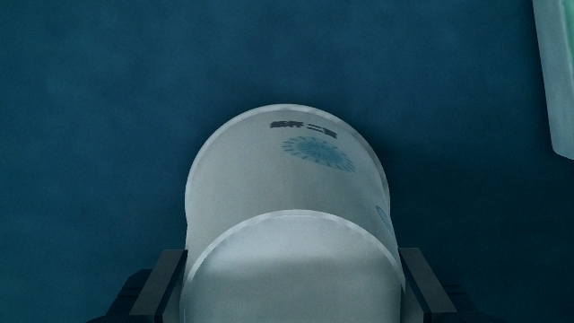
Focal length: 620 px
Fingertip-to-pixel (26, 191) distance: 11.5 cm.
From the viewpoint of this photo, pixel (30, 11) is 20.4 cm away.
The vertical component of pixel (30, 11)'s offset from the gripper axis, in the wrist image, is 6.7 cm up.
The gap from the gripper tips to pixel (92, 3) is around 11.7 cm.
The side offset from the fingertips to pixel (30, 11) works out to 8.5 cm left.
